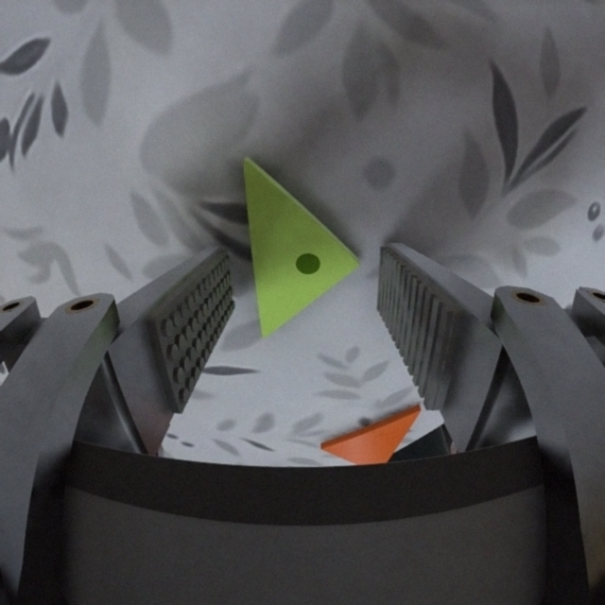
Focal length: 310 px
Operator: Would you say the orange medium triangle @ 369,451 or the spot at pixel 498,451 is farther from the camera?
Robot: The orange medium triangle @ 369,451.
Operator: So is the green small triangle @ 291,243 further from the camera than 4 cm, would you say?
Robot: Yes.
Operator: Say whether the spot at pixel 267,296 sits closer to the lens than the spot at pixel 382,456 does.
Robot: Yes.
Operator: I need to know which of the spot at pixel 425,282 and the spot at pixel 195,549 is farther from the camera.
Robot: The spot at pixel 425,282.
